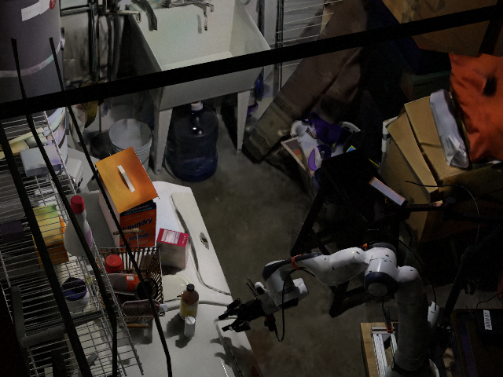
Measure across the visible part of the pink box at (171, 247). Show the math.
Physical size ≈ 13.5 cm
Edge pixels: (156, 245), (188, 251)
Size in the image = √((188 − 156)² + (251 − 245)²) = 33 px
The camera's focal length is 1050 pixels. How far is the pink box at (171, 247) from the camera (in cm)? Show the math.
Depth = focal length × physical size / size in the image = 1050 × 13.5 / 33 = 429.5 cm
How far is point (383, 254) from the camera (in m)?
3.688
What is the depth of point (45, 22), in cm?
398.4
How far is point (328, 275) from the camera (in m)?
3.709
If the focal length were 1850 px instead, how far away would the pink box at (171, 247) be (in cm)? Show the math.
Depth = focal length × physical size / size in the image = 1850 × 13.5 / 33 = 756.8 cm
